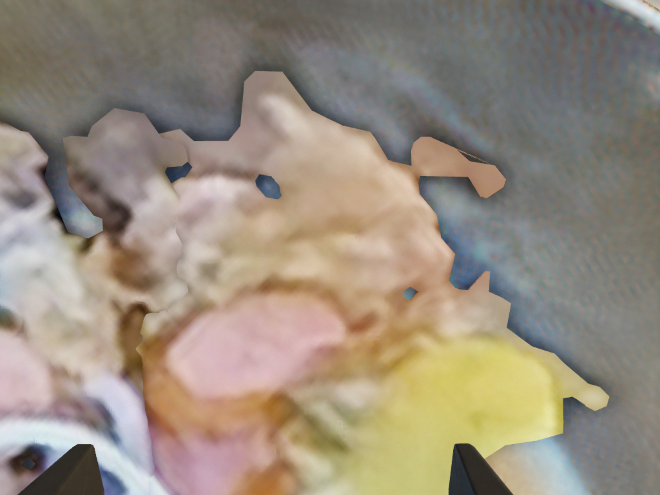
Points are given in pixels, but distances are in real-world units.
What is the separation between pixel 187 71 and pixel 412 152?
55 millimetres

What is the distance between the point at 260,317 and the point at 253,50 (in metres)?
0.064

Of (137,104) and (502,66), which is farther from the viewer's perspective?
(137,104)

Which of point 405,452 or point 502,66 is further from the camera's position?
point 405,452

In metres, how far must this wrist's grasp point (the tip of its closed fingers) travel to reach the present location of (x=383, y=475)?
0.052

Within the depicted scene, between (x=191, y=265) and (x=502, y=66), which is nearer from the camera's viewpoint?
(x=502, y=66)

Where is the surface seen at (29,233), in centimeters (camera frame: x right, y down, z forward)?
(-7.1, -0.3, 17.7)

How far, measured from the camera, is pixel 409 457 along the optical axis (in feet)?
0.584

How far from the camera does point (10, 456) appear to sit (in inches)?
7.11

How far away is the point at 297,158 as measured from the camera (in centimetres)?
16.9

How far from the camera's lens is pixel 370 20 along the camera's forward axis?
0.511ft

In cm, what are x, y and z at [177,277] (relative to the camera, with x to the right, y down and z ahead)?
(-3.9, 0.8, 19.0)

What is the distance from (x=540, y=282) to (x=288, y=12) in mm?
84

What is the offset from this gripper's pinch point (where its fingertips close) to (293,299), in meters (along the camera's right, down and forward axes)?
(0.001, -0.026, 0.053)

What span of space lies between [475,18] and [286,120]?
0.045 meters

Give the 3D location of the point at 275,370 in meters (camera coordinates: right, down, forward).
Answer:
(-0.013, 0.029, 0.179)

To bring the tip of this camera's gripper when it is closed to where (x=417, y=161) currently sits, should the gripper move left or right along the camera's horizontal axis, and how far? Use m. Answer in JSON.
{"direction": "right", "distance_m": 0.029}

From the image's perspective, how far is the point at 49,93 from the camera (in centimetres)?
17.3

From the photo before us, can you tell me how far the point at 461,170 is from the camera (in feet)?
0.532

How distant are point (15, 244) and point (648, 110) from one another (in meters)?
0.142

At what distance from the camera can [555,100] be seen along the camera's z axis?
15.2 cm

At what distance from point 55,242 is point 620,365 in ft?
0.449

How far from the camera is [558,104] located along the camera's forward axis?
5.99 inches

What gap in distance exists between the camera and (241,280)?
190mm
